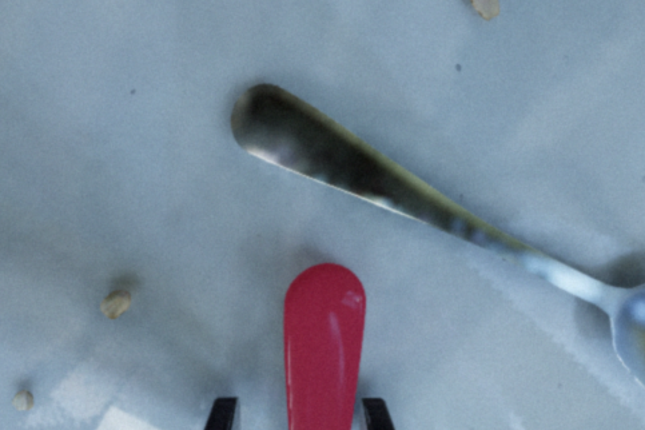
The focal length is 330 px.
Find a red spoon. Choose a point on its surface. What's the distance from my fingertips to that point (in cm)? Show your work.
Where the fingertips would meet: at (298, 424), depth ≈ 9.9 cm
Red spoon: at (321, 371), depth ≈ 8.8 cm
Forward = object depth - fingertip depth = 8.8 - 9.9 = -1.1 cm
Right of the fingertips ≈ 0.6 cm
Down from the fingertips ≈ -2.2 cm
Straight-line distance = √(forward² + right² + down²) = √((-1.1)² + 0.6² + (-2.2)²) = 2.5 cm
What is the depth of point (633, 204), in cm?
8.8
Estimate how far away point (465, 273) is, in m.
0.09
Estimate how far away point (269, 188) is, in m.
0.09
